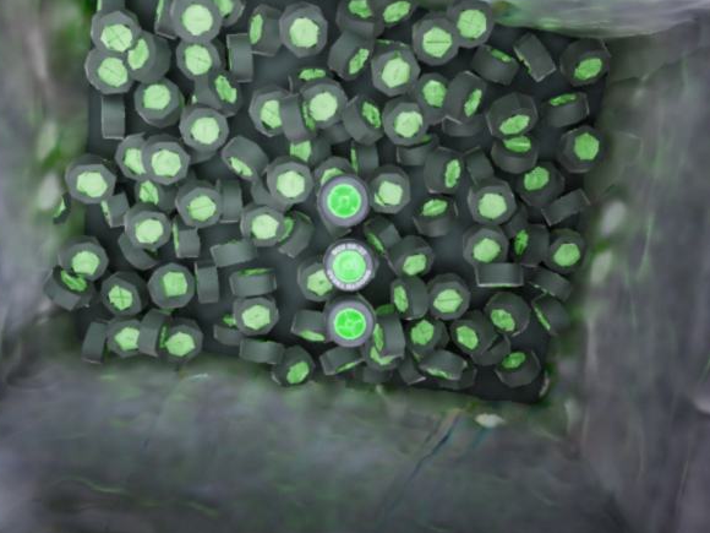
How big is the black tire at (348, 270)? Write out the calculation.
Actual span ≈ 5.1 cm
Opposite edges: (348, 239), (348, 291)
Span in pixels = 291 - 239 = 52 px
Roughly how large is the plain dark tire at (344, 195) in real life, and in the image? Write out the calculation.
Actual span ≈ 5.0 cm
Opposite edges: (344, 173), (344, 226)
Span in pixels = 226 - 173 = 53 px
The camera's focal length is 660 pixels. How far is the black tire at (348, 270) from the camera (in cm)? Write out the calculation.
Distance from the camera = focal length · actual span / span in pixels = 660 · 5.1 / 52 = 64.7 cm
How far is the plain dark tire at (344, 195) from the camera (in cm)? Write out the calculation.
Distance from the camera = focal length · actual span / span in pixels = 660 · 5.0 / 53 = 62.3 cm
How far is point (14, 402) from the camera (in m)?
0.596
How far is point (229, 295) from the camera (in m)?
0.763
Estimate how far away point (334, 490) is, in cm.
55.3
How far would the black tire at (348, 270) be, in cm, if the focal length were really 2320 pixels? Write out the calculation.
Distance from the camera = focal length · actual span / span in pixels = 2320 · 5.1 / 52 = 227.5 cm
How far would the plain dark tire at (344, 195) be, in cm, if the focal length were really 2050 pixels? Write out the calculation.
Distance from the camera = focal length · actual span / span in pixels = 2050 · 5.0 / 53 = 193.4 cm
